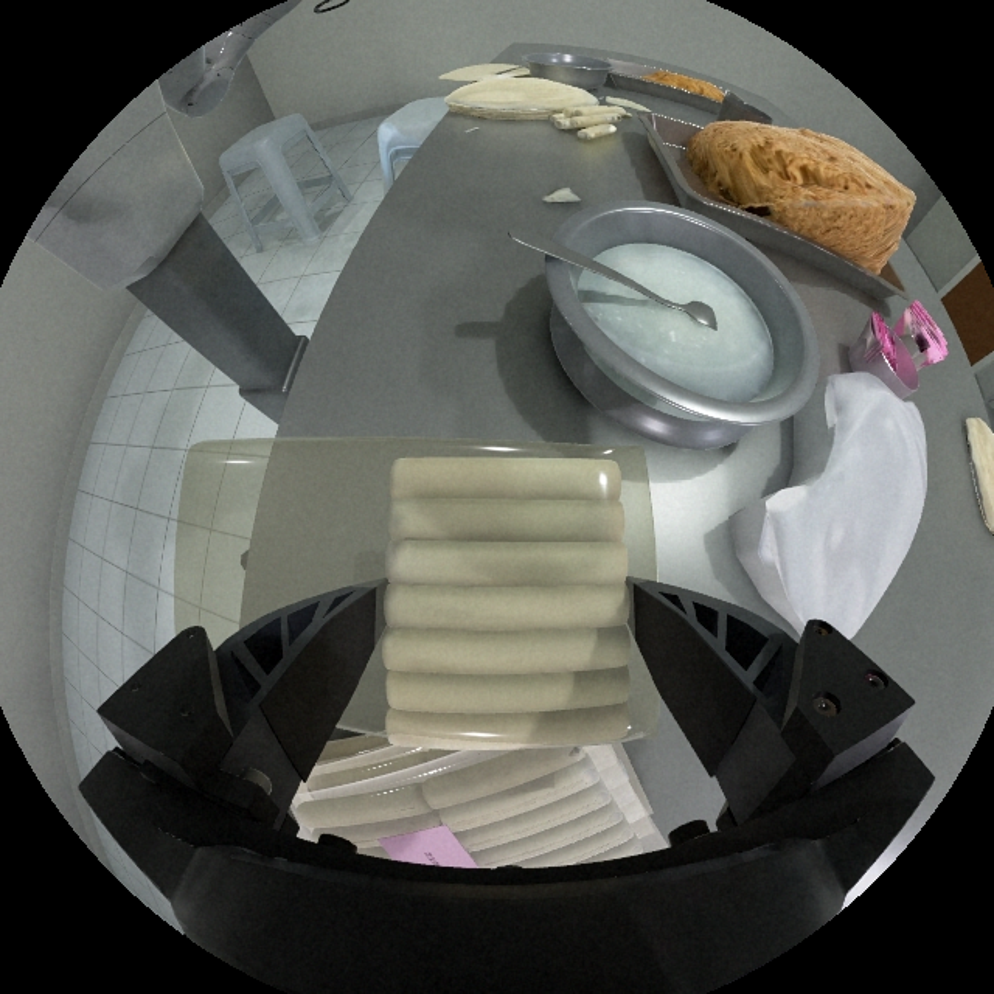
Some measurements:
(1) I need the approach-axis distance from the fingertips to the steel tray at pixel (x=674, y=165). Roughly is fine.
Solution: about 9 in
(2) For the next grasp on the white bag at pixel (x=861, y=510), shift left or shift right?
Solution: right
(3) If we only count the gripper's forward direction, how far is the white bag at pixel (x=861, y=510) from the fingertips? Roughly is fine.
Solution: about 1 in
